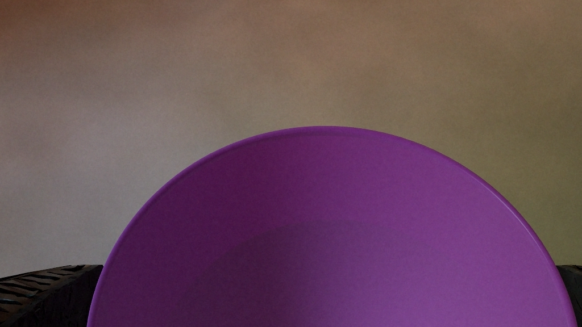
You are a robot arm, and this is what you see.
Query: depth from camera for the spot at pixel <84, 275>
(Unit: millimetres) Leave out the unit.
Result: 110
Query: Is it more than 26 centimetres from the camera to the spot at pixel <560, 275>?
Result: No
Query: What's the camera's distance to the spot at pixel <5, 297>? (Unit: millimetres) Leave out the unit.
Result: 95
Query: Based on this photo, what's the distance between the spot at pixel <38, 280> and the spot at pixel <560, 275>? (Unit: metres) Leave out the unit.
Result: 0.086
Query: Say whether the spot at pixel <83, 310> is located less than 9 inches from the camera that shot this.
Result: Yes
